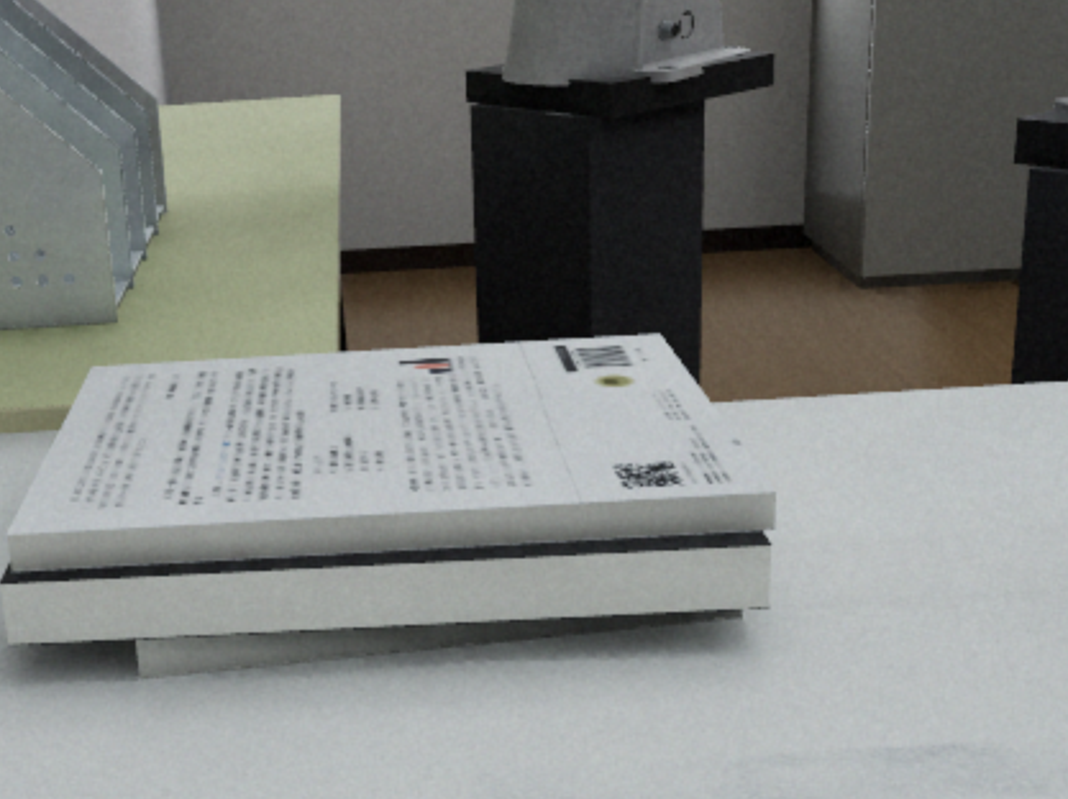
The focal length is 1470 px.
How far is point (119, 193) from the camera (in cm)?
93.4
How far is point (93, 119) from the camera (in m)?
1.00
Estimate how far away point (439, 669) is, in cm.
49.2
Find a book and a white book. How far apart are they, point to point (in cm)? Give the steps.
Book: at (621, 580), depth ≈ 48.3 cm
White book: at (487, 421), depth ≈ 56.3 cm
Gap across the image ≈ 6.0 cm
Depth gap = 56.3 − 48.3 = 8.0 cm
Distance = √(gap across the image² + depth gap²) = √(6.0² + 8.0²) = 10.0 cm
